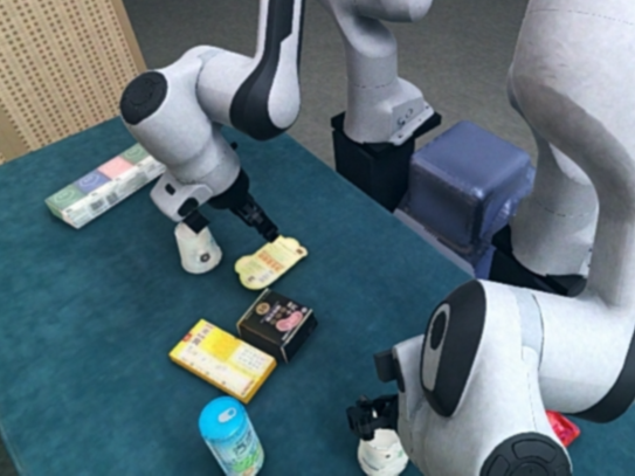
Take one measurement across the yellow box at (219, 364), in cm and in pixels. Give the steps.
Real size ~ 7.6 cm
Edge pixels: (209, 382), (235, 338)
Apparent size = sqrt((235 - 209)**2 + (382 - 338)**2) = 51 px
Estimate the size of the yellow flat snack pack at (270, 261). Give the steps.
Real size ~ 12.0 cm
Edge pixels: (240, 279), (299, 245)
Apparent size = sqrt((299 - 240)**2 + (279 - 245)**2) = 68 px
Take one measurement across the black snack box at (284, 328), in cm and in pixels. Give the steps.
Real size ~ 10.4 cm
Edge pixels: (249, 309), (305, 340)
Apparent size = sqrt((305 - 249)**2 + (340 - 309)**2) = 64 px
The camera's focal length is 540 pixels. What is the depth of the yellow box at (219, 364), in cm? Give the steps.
Depth = focal length * real size / apparent size = 540 * 7.6 / 51 = 80.5 cm
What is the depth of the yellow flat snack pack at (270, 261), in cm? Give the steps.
Depth = focal length * real size / apparent size = 540 * 12.0 / 68 = 95.3 cm
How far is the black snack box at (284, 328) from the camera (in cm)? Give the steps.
Depth = focal length * real size / apparent size = 540 * 10.4 / 64 = 87.8 cm
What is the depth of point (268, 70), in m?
0.664
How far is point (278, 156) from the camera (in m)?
1.218
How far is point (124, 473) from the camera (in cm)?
73.9
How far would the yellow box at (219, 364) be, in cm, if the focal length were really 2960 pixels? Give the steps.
Depth = focal length * real size / apparent size = 2960 * 7.6 / 51 = 441.1 cm
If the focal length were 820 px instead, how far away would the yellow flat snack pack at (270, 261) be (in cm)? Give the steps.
Depth = focal length * real size / apparent size = 820 * 12.0 / 68 = 144.7 cm
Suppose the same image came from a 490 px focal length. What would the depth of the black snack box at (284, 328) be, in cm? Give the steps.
Depth = focal length * real size / apparent size = 490 * 10.4 / 64 = 79.6 cm
